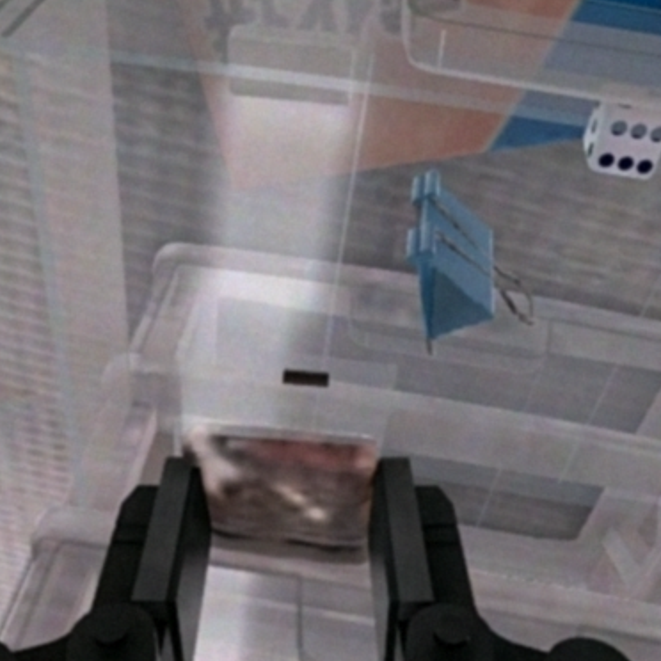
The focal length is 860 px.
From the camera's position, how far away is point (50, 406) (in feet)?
1.24

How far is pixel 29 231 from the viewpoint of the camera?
319 mm

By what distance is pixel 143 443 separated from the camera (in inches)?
10.15

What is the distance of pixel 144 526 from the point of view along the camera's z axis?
0.14 metres

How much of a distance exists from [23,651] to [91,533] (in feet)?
0.32

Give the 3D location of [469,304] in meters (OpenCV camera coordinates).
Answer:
(0.031, -0.005, 0.195)

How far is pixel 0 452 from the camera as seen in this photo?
0.41 metres

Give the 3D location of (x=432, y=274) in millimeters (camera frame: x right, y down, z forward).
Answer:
(25, -13, 211)

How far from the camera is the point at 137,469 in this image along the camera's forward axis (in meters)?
0.26

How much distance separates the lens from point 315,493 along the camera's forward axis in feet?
0.49

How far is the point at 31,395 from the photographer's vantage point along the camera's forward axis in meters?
0.38

